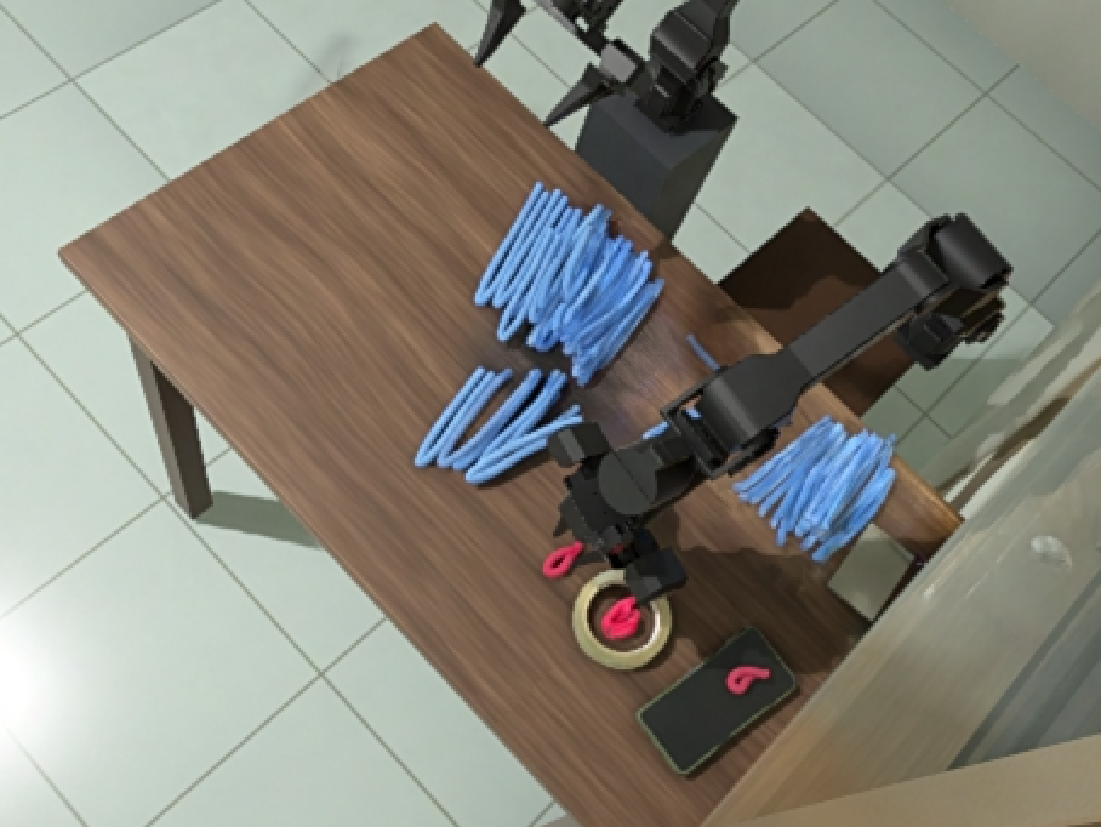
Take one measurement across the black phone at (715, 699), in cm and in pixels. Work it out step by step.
Actual span ≈ 7.4 cm
Edge pixels: (691, 669), (739, 730)
Apparent span = √((739 - 691)² + (730 - 669)²) = 78 px
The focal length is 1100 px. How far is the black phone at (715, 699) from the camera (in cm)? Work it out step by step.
Distance = focal length × actual span / apparent span = 1100 × 7.4 / 78 = 104.4 cm
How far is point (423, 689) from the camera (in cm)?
181.8
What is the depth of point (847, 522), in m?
1.21
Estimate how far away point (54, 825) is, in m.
1.65
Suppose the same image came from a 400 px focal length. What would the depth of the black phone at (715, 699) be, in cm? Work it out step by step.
Distance = focal length × actual span / apparent span = 400 × 7.4 / 78 = 37.9 cm
